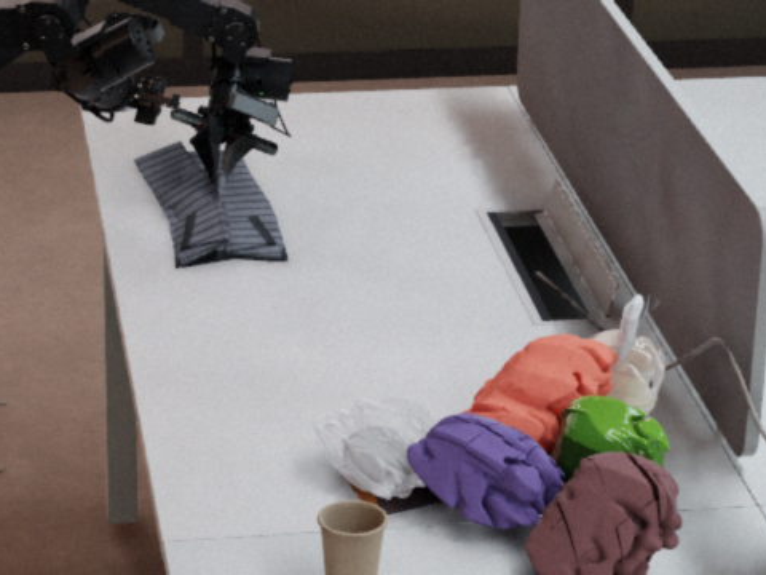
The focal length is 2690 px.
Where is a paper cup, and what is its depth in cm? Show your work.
Position in the image: (358, 527)
Endpoints: (322, 537), (382, 537)
Apparent size = 382 − 322 = 60 px
Actual size ≈ 6.5 cm
Distance from the camera = focal length × actual size / apparent size = 2690 × 6.5 / 60 = 291.4 cm
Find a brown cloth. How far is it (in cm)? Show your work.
Position in the image: (596, 523)
Endpoints: (542, 513), (678, 513)
Apparent size = 678 − 542 = 136 px
Actual size ≈ 15.3 cm
Distance from the camera = focal length × actual size / apparent size = 2690 × 15.3 / 136 = 302.6 cm
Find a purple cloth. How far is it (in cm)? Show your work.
Position in the image: (489, 459)
Endpoints: (458, 508), (512, 427)
Apparent size = √((512 − 458)² + (508 − 427)²) = 97 px
Actual size ≈ 11.6 cm
Distance from the camera = focal length × actual size / apparent size = 2690 × 11.6 / 97 = 321.7 cm
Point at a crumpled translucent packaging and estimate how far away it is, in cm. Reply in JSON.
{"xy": [388, 473], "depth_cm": 312.0}
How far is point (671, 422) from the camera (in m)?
3.34
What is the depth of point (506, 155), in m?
4.13
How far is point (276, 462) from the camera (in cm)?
322.4
